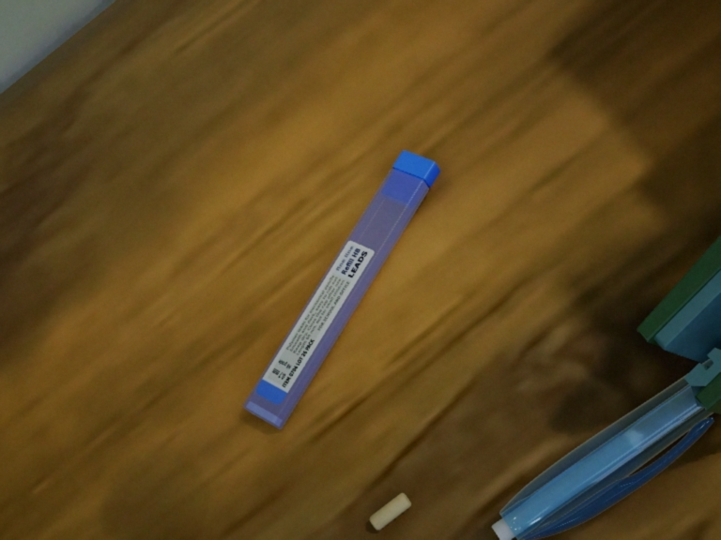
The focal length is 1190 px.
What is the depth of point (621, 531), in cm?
24.5
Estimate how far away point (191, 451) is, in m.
0.294
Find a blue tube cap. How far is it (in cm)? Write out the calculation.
Location: (412, 162)
Endpoints: (398, 156), (436, 177)
Span in pixels = √((436 − 398)² + (177 − 156)²) = 43 px
Physical span ≈ 1.1 cm
Depth = focal length × physical span / span in pixels = 1190 × 1.1 / 43 = 30.4 cm
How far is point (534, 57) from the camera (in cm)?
30.6
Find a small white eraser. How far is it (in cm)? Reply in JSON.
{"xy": [402, 503], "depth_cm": 26.3}
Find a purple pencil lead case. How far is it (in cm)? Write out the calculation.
Location: (275, 398)
Endpoints: (261, 418), (412, 176)
Span in pixels = √((412 − 261)² + (418 − 176)²) = 285 px
Physical span ≈ 7.1 cm
Depth = focal length × physical span / span in pixels = 1190 × 7.1 / 285 = 29.6 cm
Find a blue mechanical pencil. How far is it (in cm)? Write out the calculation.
Location: (570, 496)
Endpoints: (584, 442), (622, 499)
Span in pixels = √((622 − 584)² + (499 − 442)²) = 69 px
Physical span ≈ 1.3 cm
Depth = focal length × physical span / span in pixels = 1190 × 1.3 / 69 = 22.4 cm
